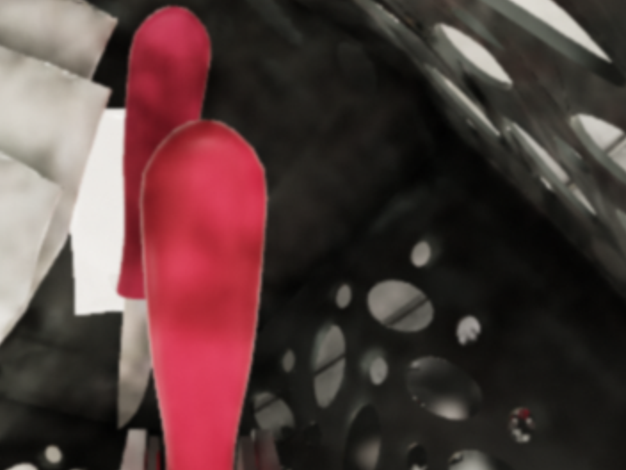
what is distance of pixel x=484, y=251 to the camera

about 16.3 cm

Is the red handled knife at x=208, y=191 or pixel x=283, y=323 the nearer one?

the red handled knife at x=208, y=191

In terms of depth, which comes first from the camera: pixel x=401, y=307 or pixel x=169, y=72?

pixel x=169, y=72

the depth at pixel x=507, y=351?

about 14.6 cm

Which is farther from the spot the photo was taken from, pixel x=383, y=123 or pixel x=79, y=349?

pixel x=79, y=349

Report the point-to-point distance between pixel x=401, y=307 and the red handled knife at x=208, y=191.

about 18.5 cm

